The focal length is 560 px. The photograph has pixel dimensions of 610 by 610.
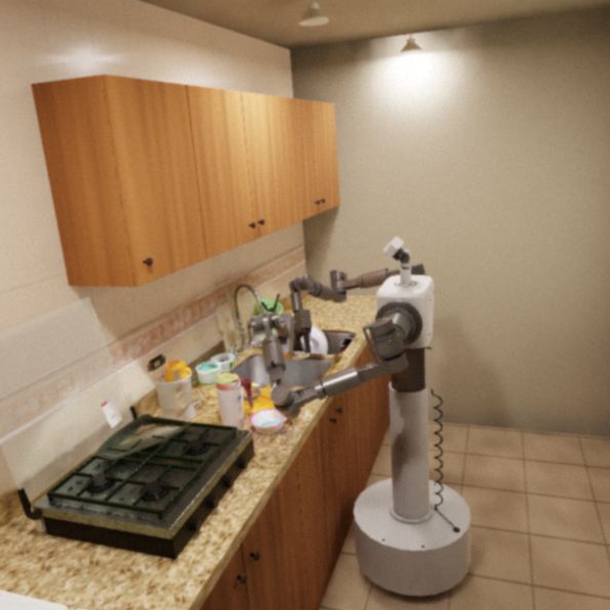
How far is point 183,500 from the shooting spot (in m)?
1.502

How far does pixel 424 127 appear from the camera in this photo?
325.5cm

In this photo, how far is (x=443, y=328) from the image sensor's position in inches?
140.53

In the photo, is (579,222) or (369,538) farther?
(579,222)

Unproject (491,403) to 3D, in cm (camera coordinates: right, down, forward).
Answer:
(121.1, 63.3, 361.0)

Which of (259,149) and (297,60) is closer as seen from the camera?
(259,149)

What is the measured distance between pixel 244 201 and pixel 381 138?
1.357 m

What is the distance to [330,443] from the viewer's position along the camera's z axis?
240.0cm

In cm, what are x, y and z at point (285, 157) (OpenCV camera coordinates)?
(-9.6, -72.9, 273.8)

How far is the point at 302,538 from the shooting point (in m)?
2.084

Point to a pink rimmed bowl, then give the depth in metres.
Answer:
(269, 421), 2.084 metres

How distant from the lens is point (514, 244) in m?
3.283

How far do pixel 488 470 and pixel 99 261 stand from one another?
97.51 inches

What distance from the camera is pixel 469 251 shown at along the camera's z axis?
3.379 m

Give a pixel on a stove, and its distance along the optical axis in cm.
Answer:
(72,410), 174.2 cm

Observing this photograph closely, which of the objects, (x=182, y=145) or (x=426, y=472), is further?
(x=426, y=472)

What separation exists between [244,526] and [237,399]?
534 mm

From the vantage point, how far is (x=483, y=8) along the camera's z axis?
103.12 inches

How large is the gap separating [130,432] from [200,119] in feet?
3.696
